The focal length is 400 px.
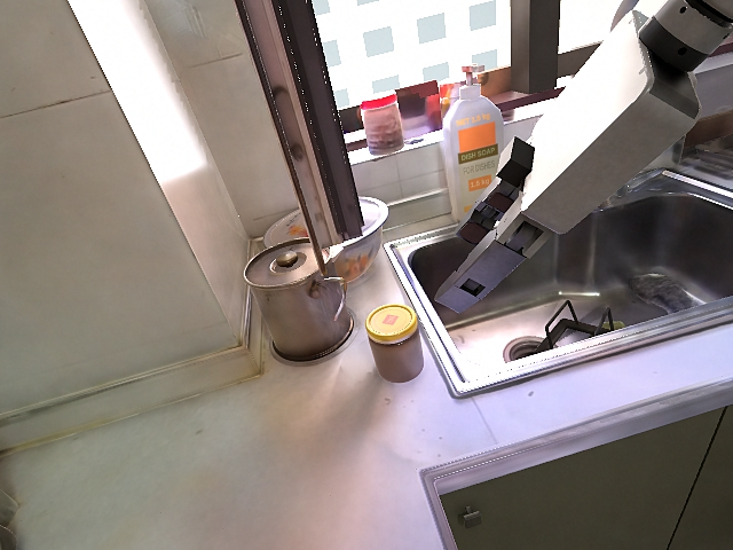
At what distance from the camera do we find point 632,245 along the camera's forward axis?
33.70 inches

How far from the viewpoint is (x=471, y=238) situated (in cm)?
53.2

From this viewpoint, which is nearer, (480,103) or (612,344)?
(612,344)

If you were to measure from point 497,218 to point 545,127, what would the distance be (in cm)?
13.5

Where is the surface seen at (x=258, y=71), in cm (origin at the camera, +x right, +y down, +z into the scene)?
(-9.4, -17.6, 34.8)

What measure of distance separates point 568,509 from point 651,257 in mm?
586

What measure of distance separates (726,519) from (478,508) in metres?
0.529

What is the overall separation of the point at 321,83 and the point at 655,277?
33.42 inches

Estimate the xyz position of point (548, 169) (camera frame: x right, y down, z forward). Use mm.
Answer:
(149, -87, 329)

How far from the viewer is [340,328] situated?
61.3 cm

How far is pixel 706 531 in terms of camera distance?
0.709 m

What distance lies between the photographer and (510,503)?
1.748ft

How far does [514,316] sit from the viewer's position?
903 millimetres

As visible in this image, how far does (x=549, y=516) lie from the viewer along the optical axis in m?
0.571

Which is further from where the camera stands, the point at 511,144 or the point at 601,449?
the point at 601,449

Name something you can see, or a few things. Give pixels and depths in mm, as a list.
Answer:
- small jar (389,356): 503 mm
- steel canister (298,324): 571 mm

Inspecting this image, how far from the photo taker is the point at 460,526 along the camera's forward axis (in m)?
0.539
